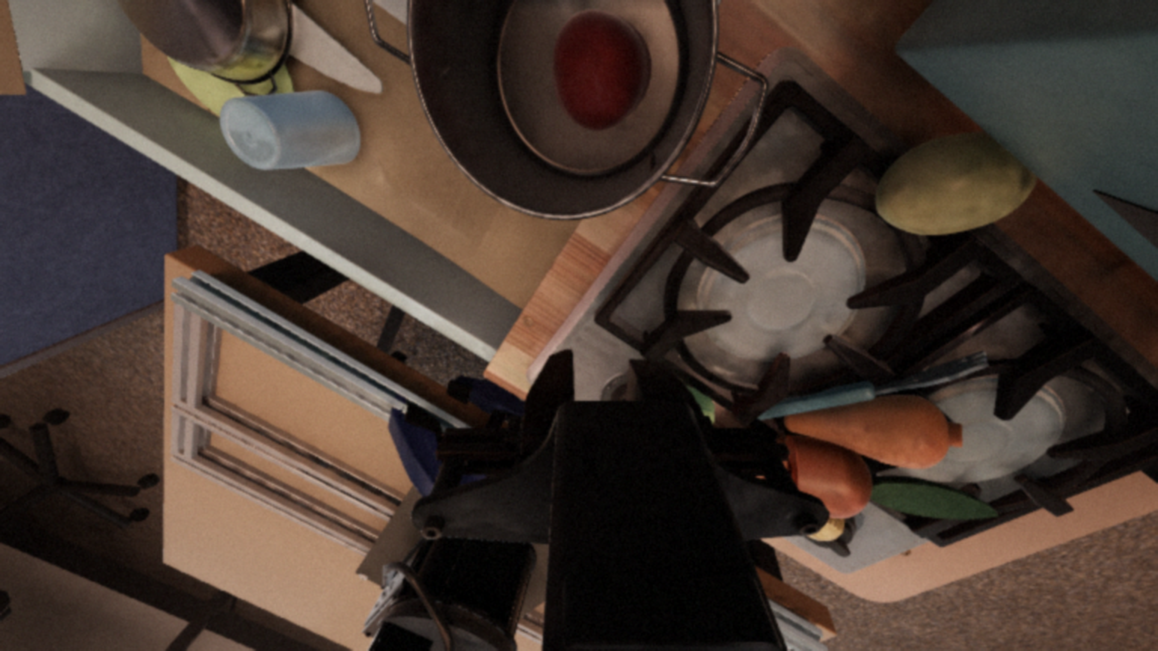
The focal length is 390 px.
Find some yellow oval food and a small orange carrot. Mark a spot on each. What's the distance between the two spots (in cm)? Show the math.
Yellow oval food: pixel (983, 180), depth ≈ 12.2 cm
Small orange carrot: pixel (870, 425), depth ≈ 17.8 cm
Gap across the image ≈ 9.2 cm
Depth gap = 17.8 − 12.2 = 5.6 cm
Distance = √(gap across the image² + depth gap²) = √(9.2² + 5.6²) = 10.8 cm
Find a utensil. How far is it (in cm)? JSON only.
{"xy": [792, 406], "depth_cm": 20.6}
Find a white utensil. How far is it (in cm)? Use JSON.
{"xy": [303, 42], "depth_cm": 25.4}
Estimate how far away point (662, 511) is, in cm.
5.7
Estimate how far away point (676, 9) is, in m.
0.152
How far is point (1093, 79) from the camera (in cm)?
6.2
